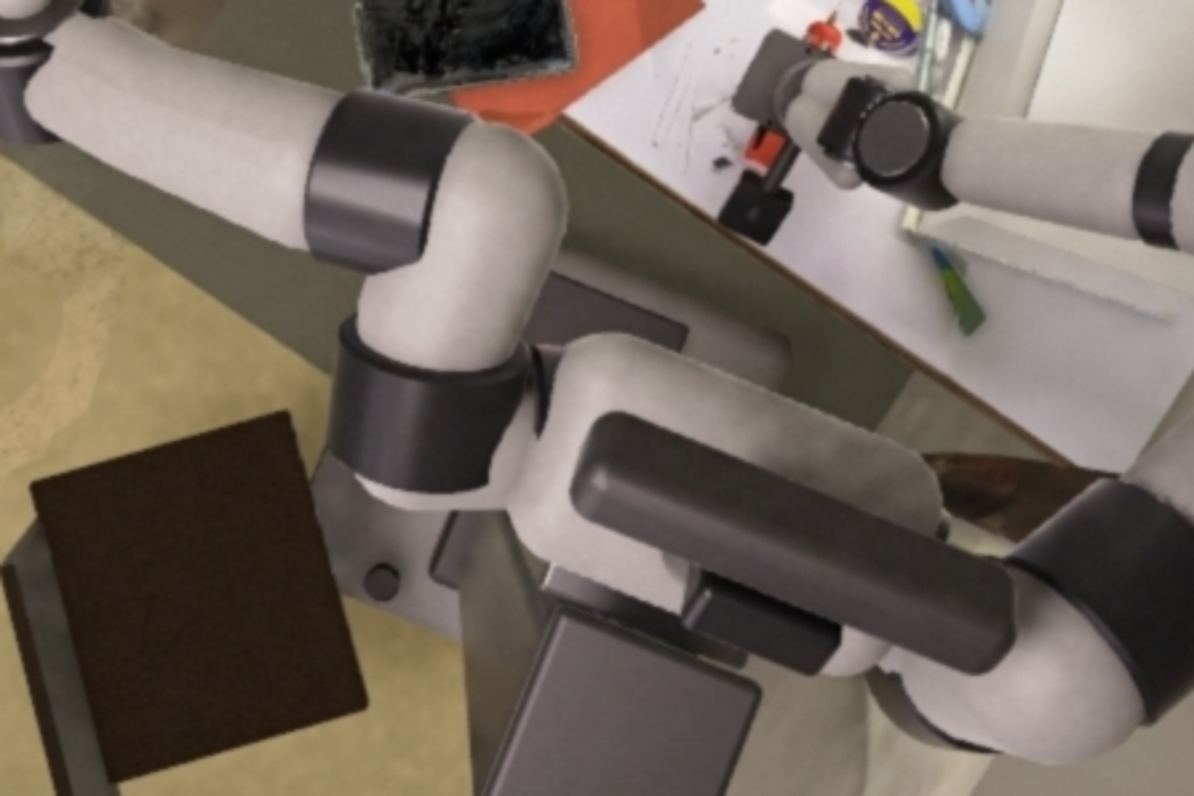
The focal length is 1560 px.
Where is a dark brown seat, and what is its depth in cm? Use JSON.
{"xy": [217, 661], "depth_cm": 150.2}
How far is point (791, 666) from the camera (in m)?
0.609
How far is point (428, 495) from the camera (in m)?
0.757
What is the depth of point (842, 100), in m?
1.003
